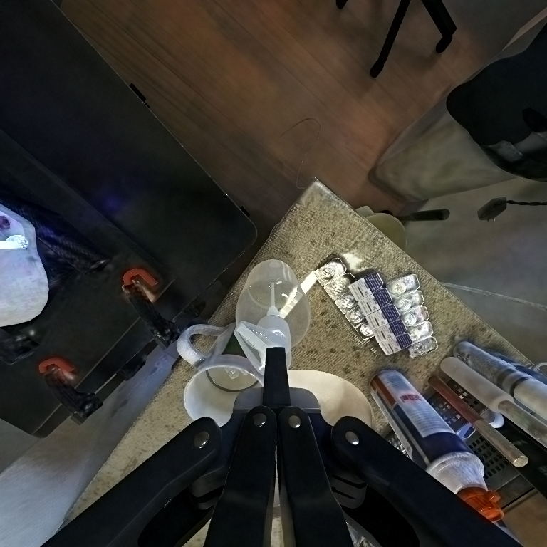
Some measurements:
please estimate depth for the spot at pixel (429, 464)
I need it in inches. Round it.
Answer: 8
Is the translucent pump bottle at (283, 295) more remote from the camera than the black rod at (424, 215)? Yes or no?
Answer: No.
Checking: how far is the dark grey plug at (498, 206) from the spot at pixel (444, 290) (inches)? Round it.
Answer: 19
